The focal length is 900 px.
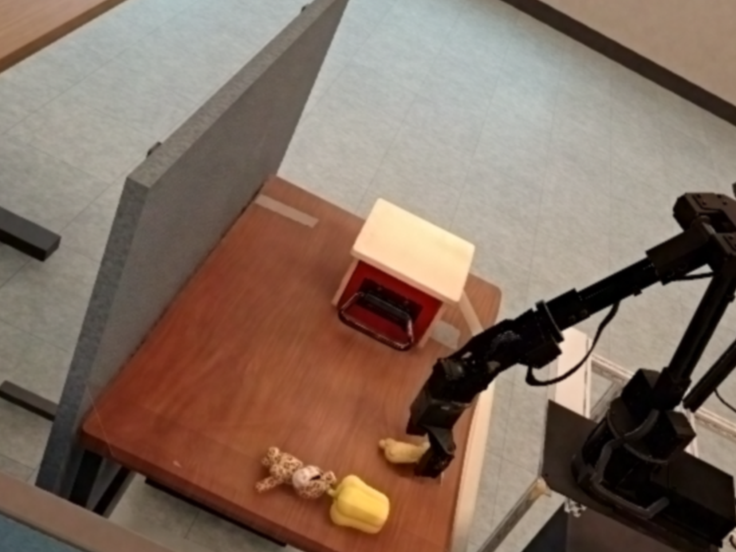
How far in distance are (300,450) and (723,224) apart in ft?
1.644

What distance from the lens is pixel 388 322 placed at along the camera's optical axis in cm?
118.5

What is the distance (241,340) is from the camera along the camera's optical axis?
1.079 metres

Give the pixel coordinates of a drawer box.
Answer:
(400, 241)

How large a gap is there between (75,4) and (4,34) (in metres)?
0.188

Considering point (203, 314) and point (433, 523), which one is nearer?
point (433, 523)

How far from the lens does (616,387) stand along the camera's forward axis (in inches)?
54.94

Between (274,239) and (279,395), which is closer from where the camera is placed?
(279,395)

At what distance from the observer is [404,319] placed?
1163 millimetres

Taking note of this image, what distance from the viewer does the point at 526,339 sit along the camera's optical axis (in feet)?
2.931

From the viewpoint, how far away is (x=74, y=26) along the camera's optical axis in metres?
1.499

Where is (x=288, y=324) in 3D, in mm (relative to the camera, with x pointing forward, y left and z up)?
(1134, 98, -62)

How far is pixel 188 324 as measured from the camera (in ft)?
3.490

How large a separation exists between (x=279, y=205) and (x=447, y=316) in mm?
294

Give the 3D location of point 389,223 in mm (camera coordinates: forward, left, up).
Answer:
(1213, -29, 71)

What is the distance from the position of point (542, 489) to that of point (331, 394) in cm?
27.9

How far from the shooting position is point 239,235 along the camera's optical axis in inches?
48.64

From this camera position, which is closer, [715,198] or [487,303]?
[715,198]
